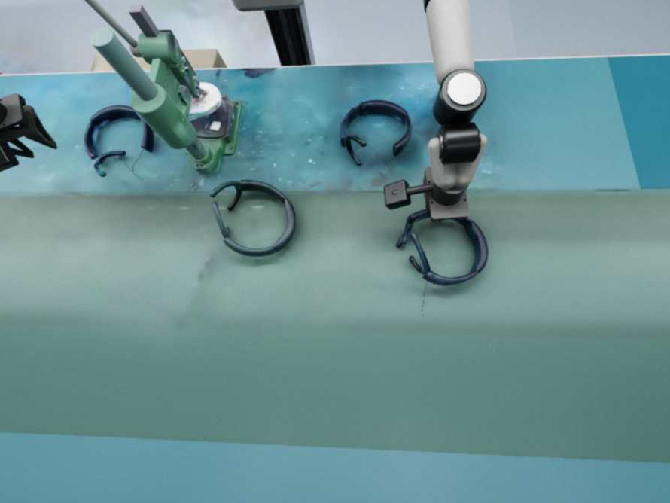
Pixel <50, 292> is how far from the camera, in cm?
Roughly 74.5 cm.
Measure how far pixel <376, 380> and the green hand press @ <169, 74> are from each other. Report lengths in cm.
Roughly 68.0 cm.
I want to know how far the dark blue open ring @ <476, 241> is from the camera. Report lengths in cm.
Roughly 65.4 cm.
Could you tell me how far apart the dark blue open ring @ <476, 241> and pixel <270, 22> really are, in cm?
Roughly 84.2 cm.
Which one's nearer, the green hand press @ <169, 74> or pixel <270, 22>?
The green hand press @ <169, 74>.
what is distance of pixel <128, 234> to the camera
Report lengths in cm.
Roughly 76.7 cm.
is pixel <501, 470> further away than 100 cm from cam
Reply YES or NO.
NO.
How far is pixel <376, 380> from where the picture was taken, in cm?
Roughly 62.3 cm.
